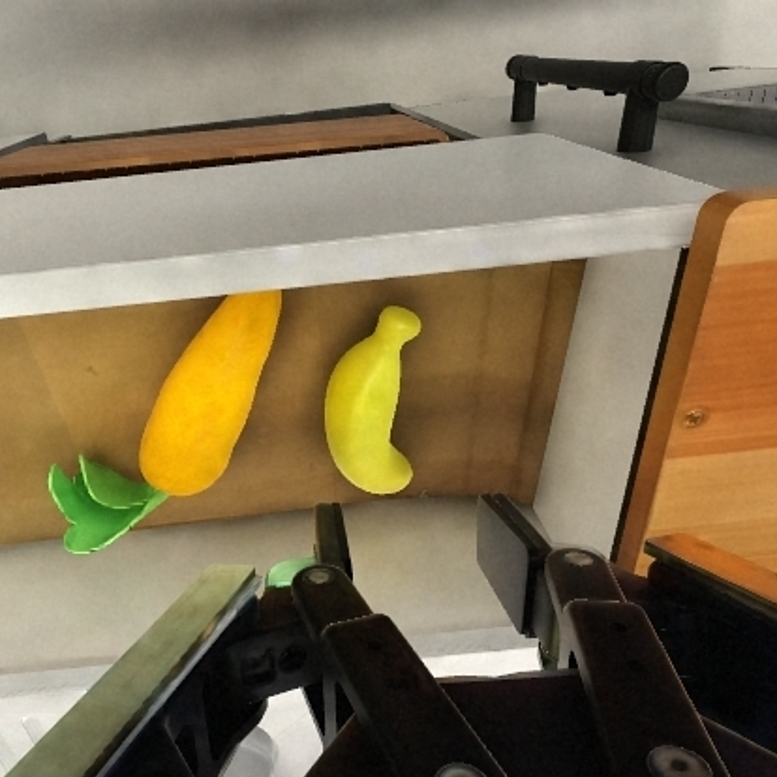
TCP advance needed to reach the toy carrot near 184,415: 73 millimetres
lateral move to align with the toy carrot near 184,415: Left: 72 millimetres
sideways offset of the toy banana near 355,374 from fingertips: Left: 6 millimetres
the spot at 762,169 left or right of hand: Right
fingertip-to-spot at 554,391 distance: 132 millimetres
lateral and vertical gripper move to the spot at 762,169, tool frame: Right: 152 millimetres, up: 101 millimetres
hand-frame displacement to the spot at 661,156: Right: 138 millimetres, up: 111 millimetres, forward: 147 millimetres
